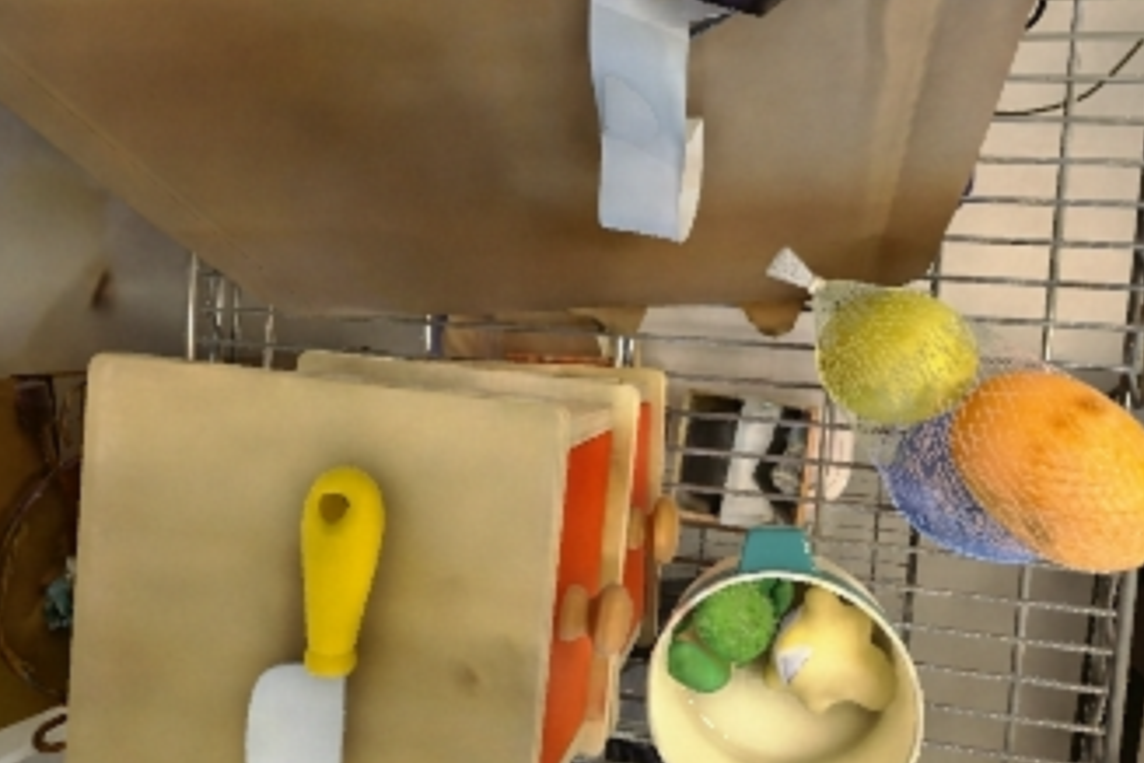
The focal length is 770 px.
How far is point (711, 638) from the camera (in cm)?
39.2
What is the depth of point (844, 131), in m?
0.276
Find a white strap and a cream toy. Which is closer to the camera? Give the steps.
White strap: pixel (666, 155), depth ~ 23.2 cm
Cream toy: pixel (820, 666), depth ~ 37.9 cm
Compare the depths: 23.2 < 37.9
Closer to the camera: white strap
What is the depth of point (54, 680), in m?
0.999
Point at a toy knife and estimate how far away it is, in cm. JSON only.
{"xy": [351, 547], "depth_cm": 20.3}
